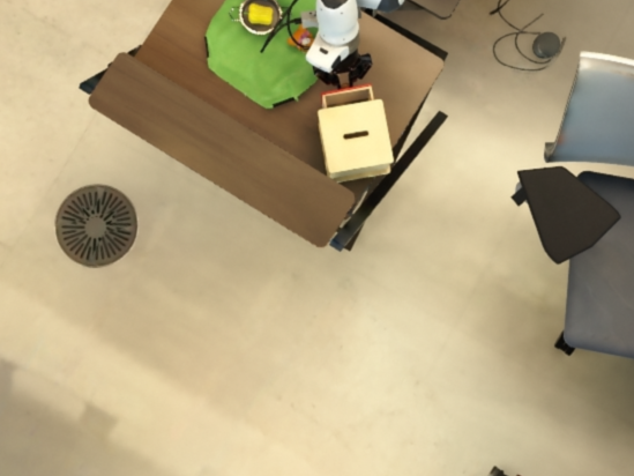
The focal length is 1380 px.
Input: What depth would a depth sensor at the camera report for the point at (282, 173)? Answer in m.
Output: about 3.08 meters
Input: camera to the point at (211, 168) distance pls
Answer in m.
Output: about 3.09 meters
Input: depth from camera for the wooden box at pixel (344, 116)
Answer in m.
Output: about 3.12 meters
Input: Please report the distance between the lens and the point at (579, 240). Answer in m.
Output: about 3.19 meters
